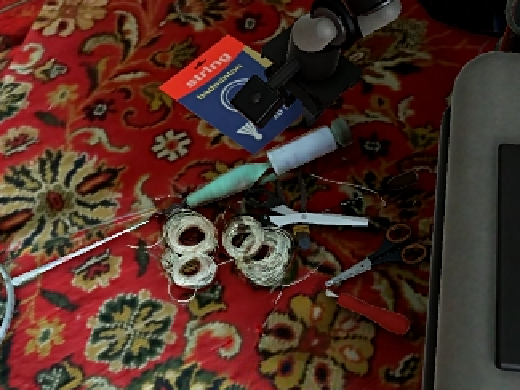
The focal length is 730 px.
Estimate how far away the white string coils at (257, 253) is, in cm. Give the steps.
Actual size ≈ 7.7 cm
Opposite edges: (222, 240), (289, 265)
Apparent size = sqrt((289 - 222)^2 + (265 - 240)^2) = 72 px
Distance from the camera = focal length * actual size / apparent size = 730 * 7.7 / 72 = 78.1 cm
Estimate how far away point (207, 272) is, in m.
0.77
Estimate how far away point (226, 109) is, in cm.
91.8
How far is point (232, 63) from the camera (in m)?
0.97
